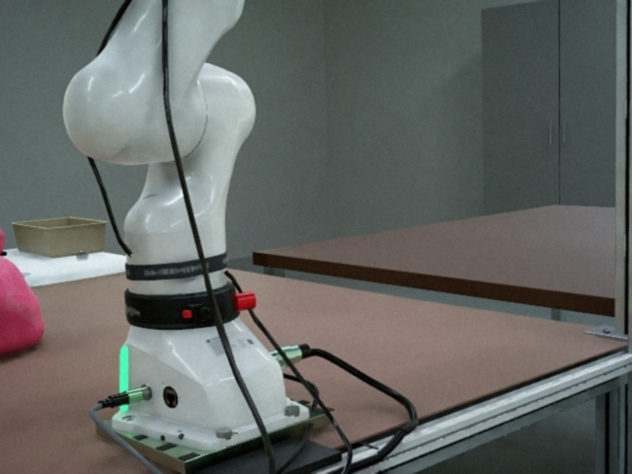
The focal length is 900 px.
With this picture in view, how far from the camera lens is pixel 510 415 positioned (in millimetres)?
1083

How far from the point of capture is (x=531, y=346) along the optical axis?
1.29 meters

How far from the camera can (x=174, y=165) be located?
99.4cm

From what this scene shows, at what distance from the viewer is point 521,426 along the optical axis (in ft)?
3.79

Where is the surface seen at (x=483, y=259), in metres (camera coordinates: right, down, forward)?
(0.394, 0.052, 2.109)

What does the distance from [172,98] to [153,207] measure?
12.8cm

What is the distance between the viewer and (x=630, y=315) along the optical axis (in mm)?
1268

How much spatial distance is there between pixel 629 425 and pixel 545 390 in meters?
0.24

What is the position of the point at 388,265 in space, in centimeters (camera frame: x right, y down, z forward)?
(16.8, 6.5, 207.2)

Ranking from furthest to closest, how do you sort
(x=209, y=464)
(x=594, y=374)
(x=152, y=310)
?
(x=594, y=374)
(x=152, y=310)
(x=209, y=464)

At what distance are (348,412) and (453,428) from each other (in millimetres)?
121

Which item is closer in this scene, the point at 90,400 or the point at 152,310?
the point at 152,310

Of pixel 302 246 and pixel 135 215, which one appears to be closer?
pixel 135 215

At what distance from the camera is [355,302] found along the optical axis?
1.65 metres

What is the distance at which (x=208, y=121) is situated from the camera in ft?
3.14

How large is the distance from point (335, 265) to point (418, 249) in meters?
0.28

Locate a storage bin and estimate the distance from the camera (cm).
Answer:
(64, 243), 242.9 cm

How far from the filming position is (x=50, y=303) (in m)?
1.75
